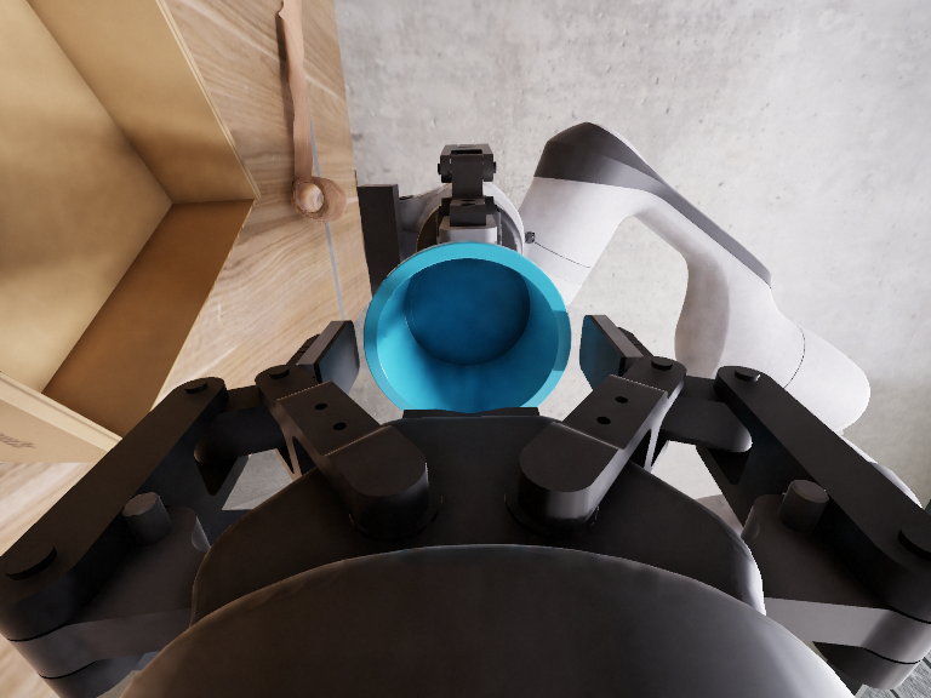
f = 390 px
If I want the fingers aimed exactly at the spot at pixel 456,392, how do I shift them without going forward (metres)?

0.005m left, 0.030m down.

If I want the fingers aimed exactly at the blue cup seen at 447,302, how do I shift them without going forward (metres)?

0.009m left, 0.004m up.

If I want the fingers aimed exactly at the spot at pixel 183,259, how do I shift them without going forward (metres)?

0.187m left, 0.002m up.

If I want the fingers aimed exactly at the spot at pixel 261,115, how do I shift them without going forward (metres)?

0.225m left, 0.106m up.

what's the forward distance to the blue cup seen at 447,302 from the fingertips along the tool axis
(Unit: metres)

0.026m.

